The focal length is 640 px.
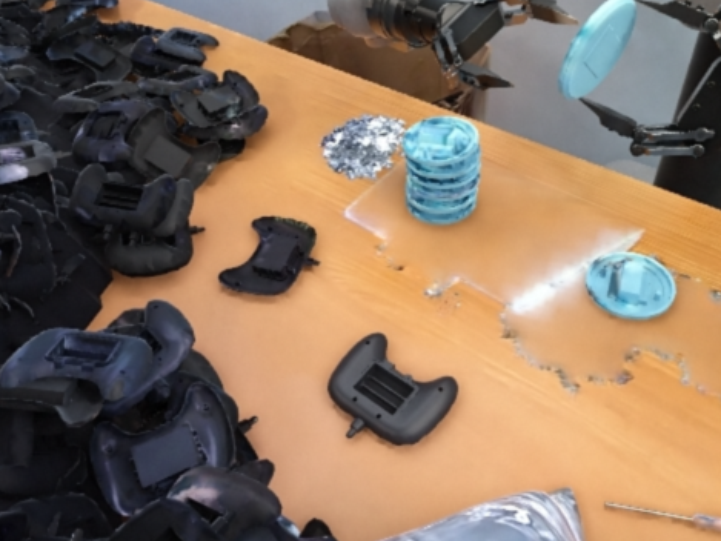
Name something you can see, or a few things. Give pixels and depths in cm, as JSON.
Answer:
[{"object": "black controller back shell", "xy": [418, 406], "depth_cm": 62.5}]

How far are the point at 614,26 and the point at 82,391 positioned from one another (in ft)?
1.82

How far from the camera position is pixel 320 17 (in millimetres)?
1507

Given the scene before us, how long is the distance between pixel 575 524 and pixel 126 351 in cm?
41.5

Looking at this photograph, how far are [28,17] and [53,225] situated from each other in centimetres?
73.3

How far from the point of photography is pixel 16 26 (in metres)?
1.14

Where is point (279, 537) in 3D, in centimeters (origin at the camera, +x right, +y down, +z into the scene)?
(-6.5, 21.1, 52.0)

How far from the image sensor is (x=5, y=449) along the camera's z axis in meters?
0.52

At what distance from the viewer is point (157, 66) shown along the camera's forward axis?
1.05m

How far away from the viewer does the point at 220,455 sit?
58.8cm

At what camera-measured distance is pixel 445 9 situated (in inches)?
26.43

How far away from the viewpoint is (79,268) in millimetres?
755

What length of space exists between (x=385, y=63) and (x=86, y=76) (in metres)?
0.78

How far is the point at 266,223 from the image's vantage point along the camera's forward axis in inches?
32.67

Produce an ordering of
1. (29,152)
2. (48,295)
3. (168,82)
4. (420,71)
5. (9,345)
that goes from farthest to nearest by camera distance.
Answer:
(420,71), (168,82), (29,152), (48,295), (9,345)

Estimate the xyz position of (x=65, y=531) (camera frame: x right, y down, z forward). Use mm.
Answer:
(-240, 210, 523)

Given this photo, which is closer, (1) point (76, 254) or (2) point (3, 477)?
(2) point (3, 477)
